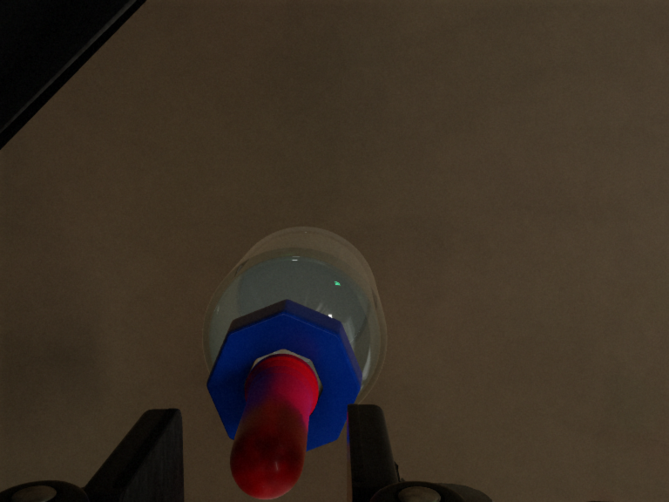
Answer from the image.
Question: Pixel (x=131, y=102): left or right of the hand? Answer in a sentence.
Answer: Pixel (x=131, y=102) lies to the gripper's left.

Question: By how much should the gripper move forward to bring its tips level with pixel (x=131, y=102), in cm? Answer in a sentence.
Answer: Looking down the gripper's axis, the fingertips are behind pixel (x=131, y=102) by 15 centimeters.

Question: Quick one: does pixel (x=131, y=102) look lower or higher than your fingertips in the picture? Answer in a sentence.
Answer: Pixel (x=131, y=102) is higher in the picture.

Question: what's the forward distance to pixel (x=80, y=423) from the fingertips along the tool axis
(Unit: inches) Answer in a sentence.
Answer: Counting only the direction the gripper points, pixel (x=80, y=423) is ahead of the jaw tips by 6 inches.

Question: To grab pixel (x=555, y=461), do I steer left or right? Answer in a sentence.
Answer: Horizontally, pixel (x=555, y=461) is offset from the gripper to the right.

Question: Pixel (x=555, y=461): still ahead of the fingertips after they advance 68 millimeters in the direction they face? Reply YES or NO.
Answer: YES.

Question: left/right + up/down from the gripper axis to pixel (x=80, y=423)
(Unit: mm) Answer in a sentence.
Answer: The sideways and vertical offset from the gripper's axis to pixel (x=80, y=423) is 89 millimeters to the left and 48 millimeters down.

